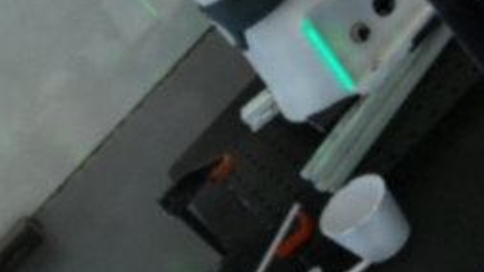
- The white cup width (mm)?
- roughly 53 mm
